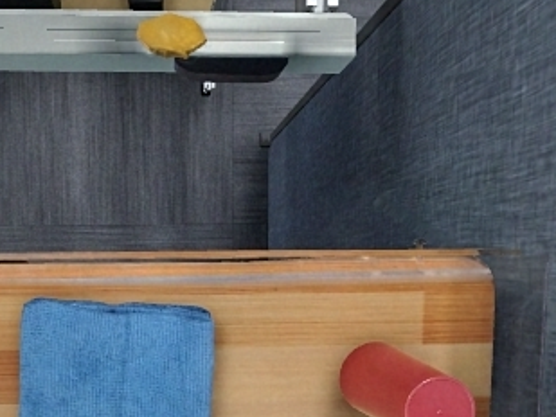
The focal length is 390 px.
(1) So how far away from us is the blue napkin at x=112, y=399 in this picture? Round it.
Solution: Looks like 18 centimetres.
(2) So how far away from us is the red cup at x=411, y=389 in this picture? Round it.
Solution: Looks like 19 centimetres.
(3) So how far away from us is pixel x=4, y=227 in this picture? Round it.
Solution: Looks like 69 centimetres.
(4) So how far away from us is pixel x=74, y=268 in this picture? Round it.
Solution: Looks like 19 centimetres.
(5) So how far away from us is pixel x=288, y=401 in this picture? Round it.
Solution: Looks like 22 centimetres.
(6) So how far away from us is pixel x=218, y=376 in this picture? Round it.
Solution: Looks like 21 centimetres.
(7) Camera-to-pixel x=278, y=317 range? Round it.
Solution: Somewhere near 22 centimetres.
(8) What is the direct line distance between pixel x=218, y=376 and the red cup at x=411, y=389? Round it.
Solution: Around 9 centimetres.
